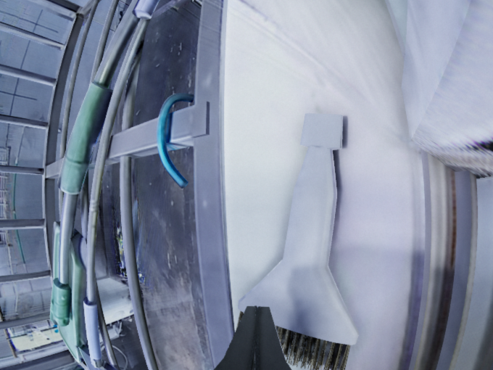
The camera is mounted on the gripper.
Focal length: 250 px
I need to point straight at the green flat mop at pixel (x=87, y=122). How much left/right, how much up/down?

Left 19.0 centimeters; up 6.2 centimeters

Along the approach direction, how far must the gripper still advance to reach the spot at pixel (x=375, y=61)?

Approximately 7.2 centimeters

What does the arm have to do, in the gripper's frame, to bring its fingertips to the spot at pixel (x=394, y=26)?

Right 7.7 centimeters; up 12.8 centimeters; forward 7.4 centimeters

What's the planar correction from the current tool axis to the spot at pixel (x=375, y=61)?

Right 6.4 centimeters; up 10.4 centimeters

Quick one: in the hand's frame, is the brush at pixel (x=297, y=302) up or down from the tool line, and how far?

Down 1.6 centimeters

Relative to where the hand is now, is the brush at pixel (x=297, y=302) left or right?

Right

